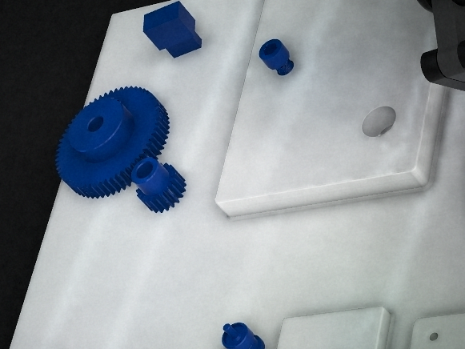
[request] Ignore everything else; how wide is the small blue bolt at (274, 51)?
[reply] 1.2 cm
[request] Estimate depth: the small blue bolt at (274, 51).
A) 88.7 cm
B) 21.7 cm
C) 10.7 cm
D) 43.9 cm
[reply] A) 88.7 cm
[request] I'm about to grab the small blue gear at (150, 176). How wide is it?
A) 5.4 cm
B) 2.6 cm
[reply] B) 2.6 cm
